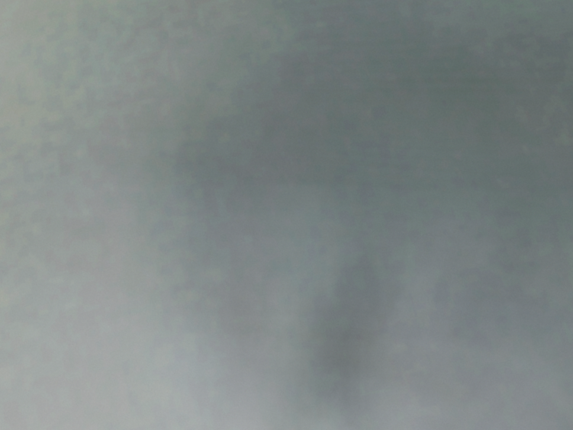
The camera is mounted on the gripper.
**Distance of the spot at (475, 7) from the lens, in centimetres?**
approx. 12.9 cm

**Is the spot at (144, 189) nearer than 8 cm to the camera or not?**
no

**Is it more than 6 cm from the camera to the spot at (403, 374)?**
yes

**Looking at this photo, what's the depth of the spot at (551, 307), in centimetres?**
approx. 10.6 cm

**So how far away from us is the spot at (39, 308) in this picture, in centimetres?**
approx. 11.2 cm

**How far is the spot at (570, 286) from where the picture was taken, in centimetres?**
approx. 10.7 cm

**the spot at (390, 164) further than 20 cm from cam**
no

